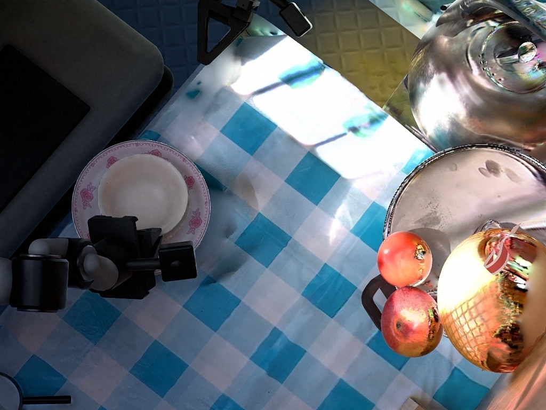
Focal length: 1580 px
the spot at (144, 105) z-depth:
2.28 m
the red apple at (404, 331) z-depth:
1.92 m
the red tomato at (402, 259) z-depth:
1.94 m
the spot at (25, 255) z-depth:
1.76 m
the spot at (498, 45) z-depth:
2.05 m
